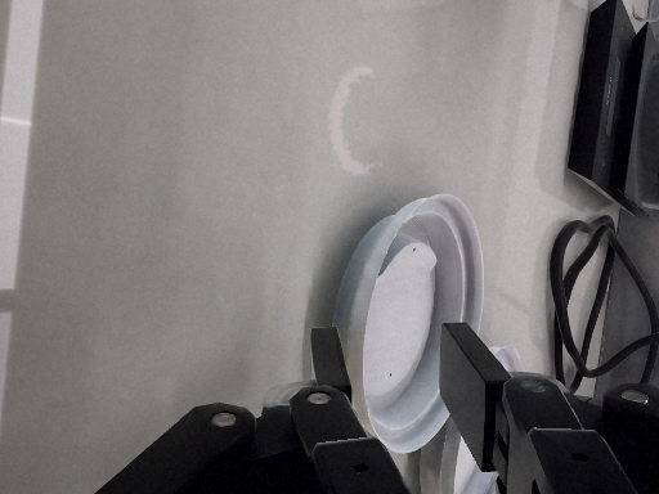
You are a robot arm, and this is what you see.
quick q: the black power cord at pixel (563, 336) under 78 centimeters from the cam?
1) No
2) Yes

2

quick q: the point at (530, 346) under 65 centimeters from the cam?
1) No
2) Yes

2

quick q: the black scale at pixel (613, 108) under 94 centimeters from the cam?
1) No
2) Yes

2

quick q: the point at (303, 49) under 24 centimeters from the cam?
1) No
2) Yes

2

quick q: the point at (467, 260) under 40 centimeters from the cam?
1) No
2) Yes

2

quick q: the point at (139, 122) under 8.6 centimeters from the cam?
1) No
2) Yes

1

